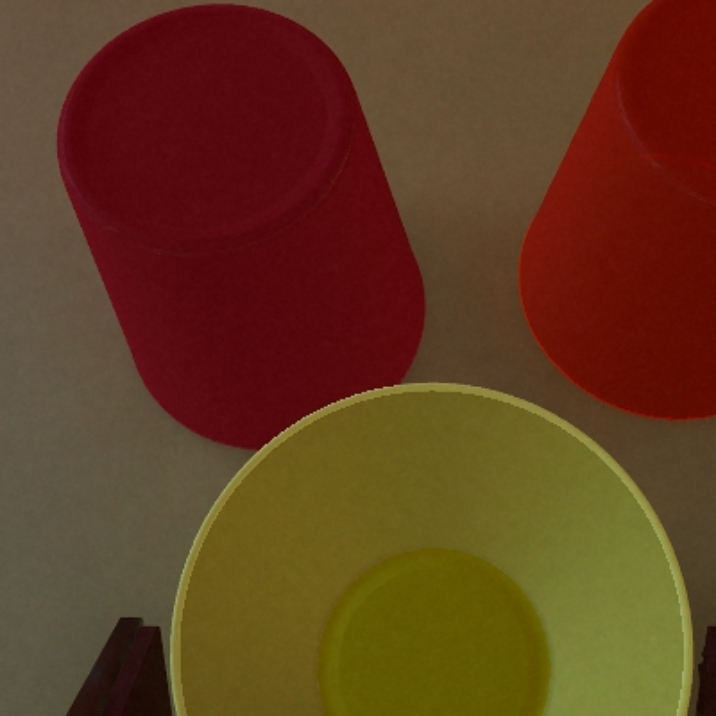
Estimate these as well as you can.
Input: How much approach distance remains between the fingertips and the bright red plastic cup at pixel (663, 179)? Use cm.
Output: approx. 4.5 cm
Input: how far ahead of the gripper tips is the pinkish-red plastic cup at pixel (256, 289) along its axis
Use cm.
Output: approx. 4.1 cm
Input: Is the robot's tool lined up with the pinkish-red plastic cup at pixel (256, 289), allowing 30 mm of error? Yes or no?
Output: no
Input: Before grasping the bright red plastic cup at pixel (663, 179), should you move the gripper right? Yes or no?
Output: yes
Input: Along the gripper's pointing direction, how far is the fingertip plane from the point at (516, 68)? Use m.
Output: approx. 0.164 m
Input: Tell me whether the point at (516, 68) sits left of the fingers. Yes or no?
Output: no
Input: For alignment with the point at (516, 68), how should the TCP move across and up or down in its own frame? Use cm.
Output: 2.4 cm to the right, then 7.7 cm up
